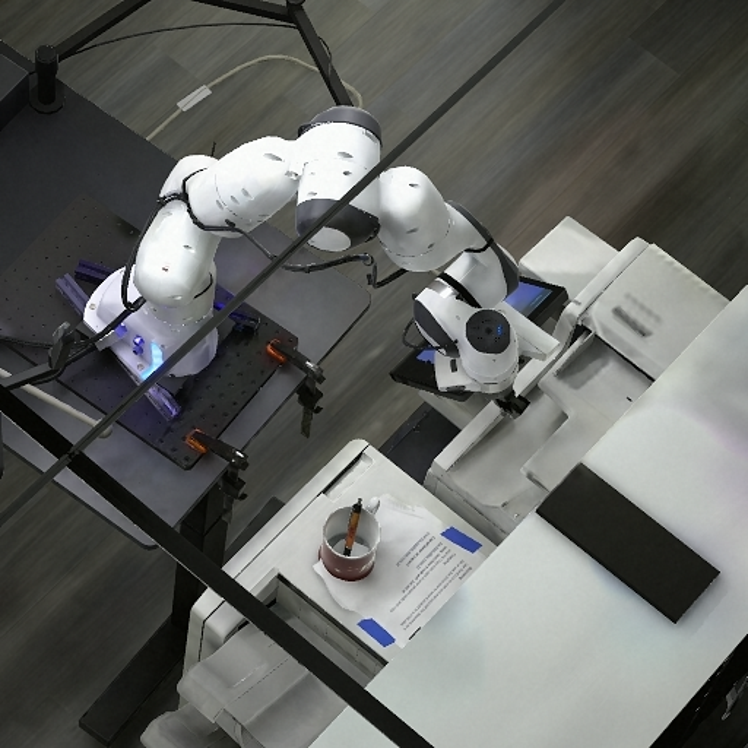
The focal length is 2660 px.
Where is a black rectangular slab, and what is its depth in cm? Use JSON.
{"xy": [687, 577], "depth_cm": 339.5}
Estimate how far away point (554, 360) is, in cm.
441.7
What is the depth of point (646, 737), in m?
3.292
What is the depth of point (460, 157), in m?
5.876
